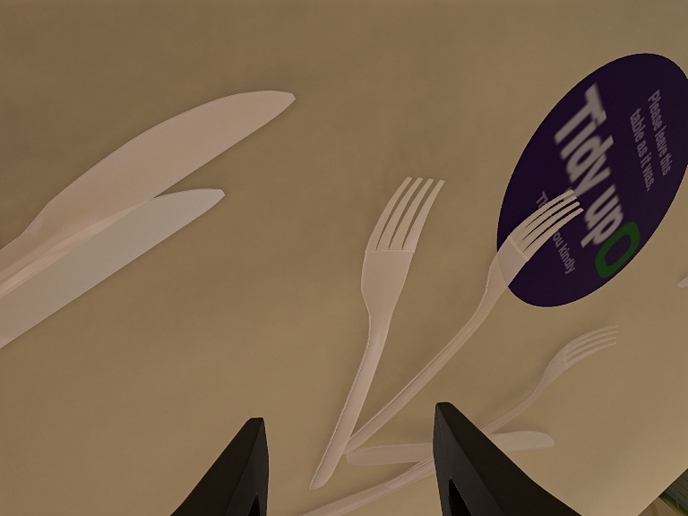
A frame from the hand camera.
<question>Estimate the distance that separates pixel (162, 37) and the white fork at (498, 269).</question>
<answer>About 159 mm.</answer>
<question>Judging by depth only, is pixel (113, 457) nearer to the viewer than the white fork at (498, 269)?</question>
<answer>yes</answer>
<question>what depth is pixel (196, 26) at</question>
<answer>It's about 132 mm away.</answer>
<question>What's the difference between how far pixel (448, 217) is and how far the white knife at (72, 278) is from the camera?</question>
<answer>58 mm farther.</answer>
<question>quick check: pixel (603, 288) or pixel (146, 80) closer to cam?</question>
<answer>Pixel (146, 80) is closer to the camera.</answer>
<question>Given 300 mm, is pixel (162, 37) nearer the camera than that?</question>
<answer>yes</answer>
